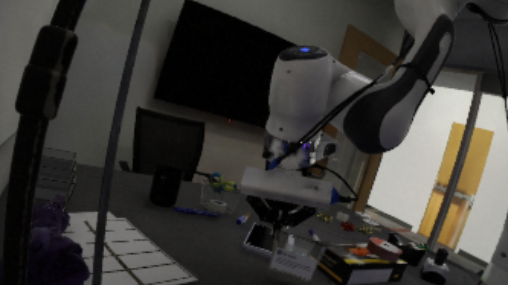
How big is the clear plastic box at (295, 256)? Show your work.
Real size ≈ 9.1 cm
Opposite edges: (271, 248), (318, 264)
Size in the image = √((318 − 271)² + (264 − 248)²) = 50 px
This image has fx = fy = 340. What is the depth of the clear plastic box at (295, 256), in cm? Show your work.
Distance = focal length × real size / size in the image = 340 × 9.1 / 50 = 61.9 cm
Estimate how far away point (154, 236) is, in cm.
70.1
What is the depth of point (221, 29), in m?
2.22
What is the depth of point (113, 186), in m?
0.95
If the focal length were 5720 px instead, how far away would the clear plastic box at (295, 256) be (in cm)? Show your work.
Distance = focal length × real size / size in the image = 5720 × 9.1 / 50 = 1041.0 cm
